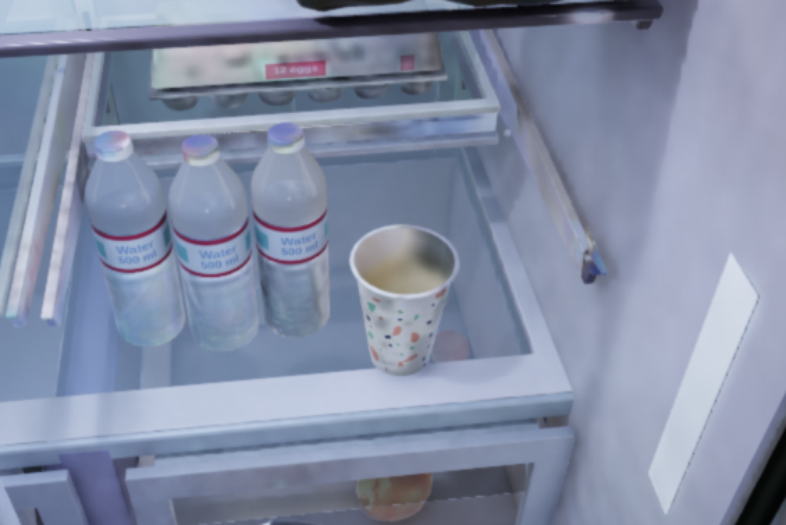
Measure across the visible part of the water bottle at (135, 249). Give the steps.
Physical size ≈ 6.2 cm
Edge pixels: (98, 257), (172, 242)
Apparent size = √((172 − 98)² + (257 − 242)²) = 76 px
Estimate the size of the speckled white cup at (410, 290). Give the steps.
Physical size ≈ 12.5 cm
Edge pixels: (396, 224), (427, 363)
Apparent size = √((427 − 396)² + (363 − 224)²) = 142 px
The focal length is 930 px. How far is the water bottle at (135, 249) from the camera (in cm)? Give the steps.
Distance from the camera = focal length × physical size / apparent size = 930 × 6.2 / 76 = 75.9 cm
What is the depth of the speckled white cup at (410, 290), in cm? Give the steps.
Distance from the camera = focal length × physical size / apparent size = 930 × 12.5 / 142 = 81.9 cm
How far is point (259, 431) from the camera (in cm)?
78.1
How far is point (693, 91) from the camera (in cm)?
54.1
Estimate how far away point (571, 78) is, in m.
0.74
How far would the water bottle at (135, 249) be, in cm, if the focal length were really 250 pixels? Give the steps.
Distance from the camera = focal length × physical size / apparent size = 250 × 6.2 / 76 = 20.4 cm
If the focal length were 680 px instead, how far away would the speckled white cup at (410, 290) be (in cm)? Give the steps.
Distance from the camera = focal length × physical size / apparent size = 680 × 12.5 / 142 = 59.9 cm
